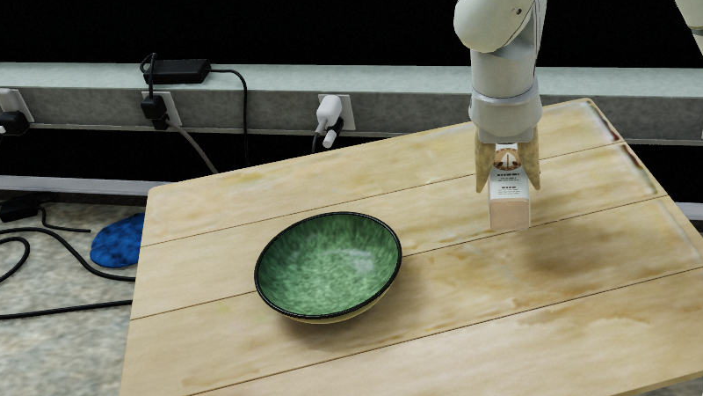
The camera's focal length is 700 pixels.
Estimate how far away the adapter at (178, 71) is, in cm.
151.0
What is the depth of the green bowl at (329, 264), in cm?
92.7
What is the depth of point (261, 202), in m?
1.147
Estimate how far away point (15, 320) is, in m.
1.599
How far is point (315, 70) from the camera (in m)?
1.547
